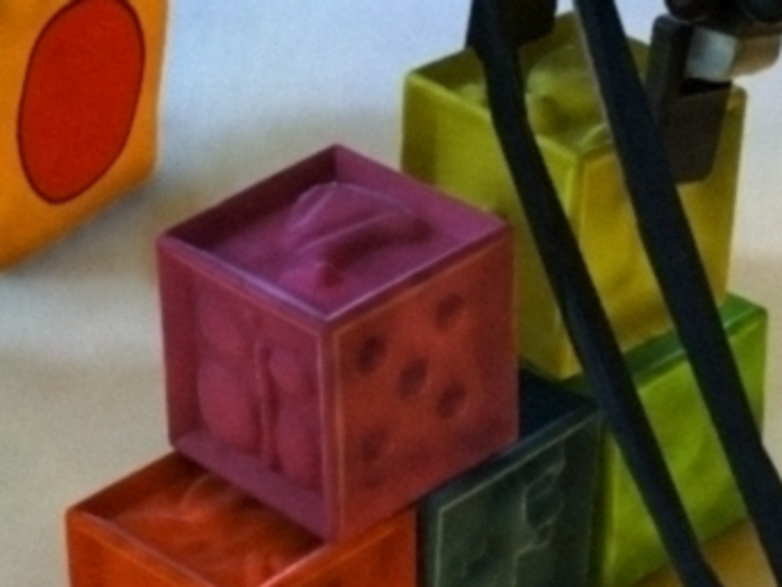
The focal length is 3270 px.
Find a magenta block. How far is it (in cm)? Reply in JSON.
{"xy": [342, 365], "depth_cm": 65.4}
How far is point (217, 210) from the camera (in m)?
0.682
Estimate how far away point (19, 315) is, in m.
0.863
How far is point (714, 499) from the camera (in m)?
0.763
